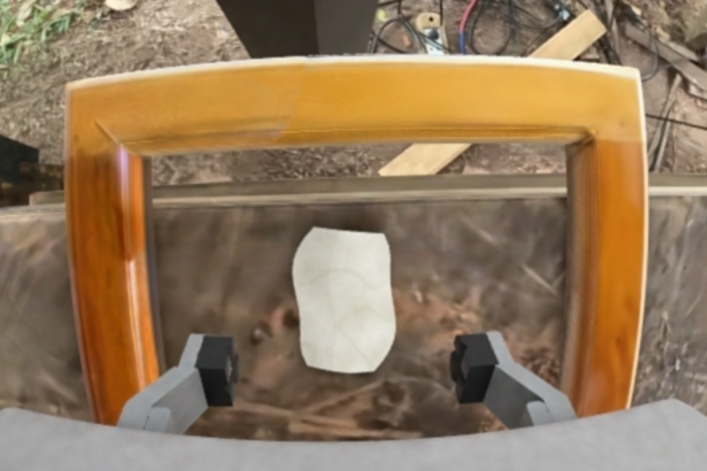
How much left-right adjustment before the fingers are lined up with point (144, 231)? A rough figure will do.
10 centimetres to the left, more or less.
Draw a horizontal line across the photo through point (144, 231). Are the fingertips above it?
No.
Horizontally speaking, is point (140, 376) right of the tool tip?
No
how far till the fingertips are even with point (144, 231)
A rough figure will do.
It's 9 centimetres.
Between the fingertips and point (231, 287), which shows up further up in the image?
Point (231, 287) is further up in the image.
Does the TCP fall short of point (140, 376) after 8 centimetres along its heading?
No
